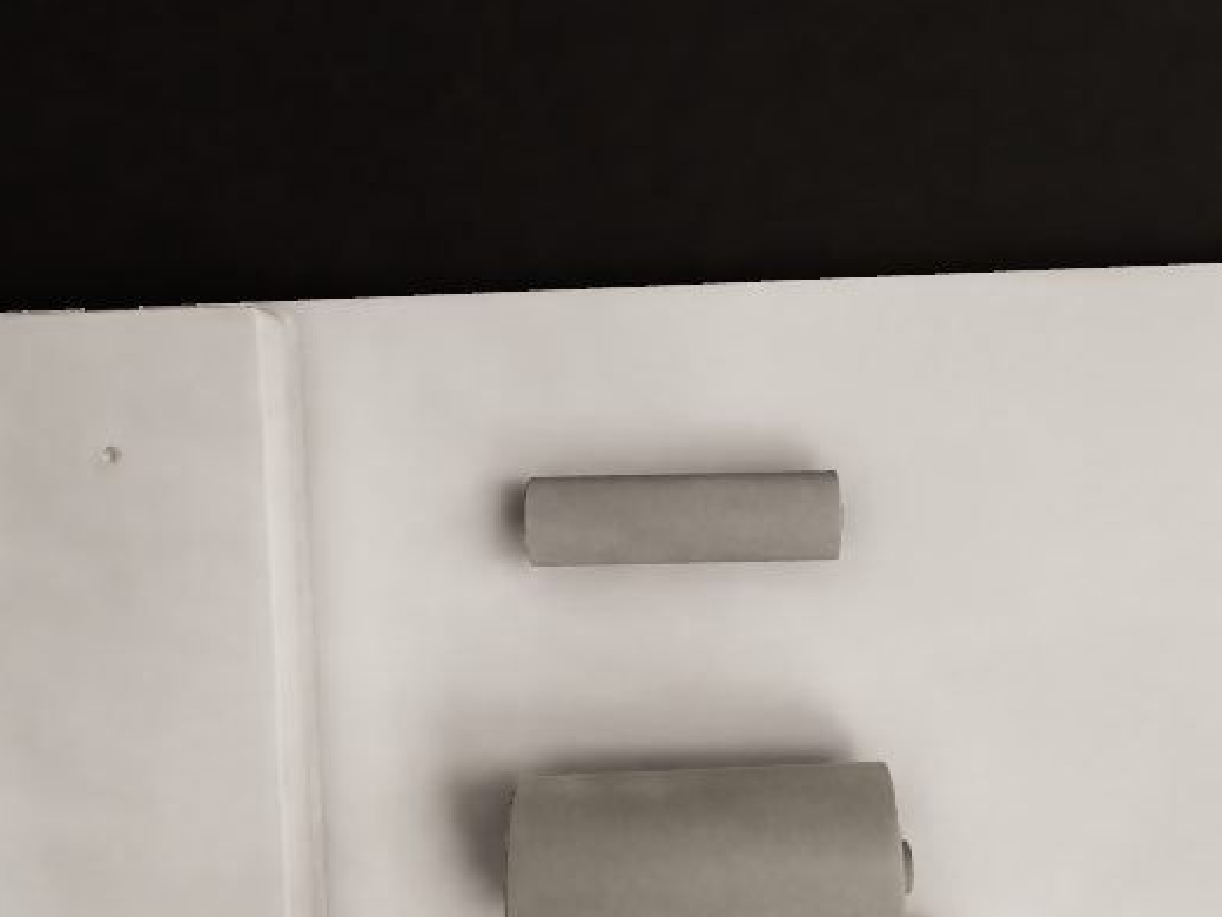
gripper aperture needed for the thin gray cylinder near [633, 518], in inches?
0.6 inches.
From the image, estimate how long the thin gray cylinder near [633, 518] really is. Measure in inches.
2.0 inches.
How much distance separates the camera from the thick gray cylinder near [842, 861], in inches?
7.5 inches.
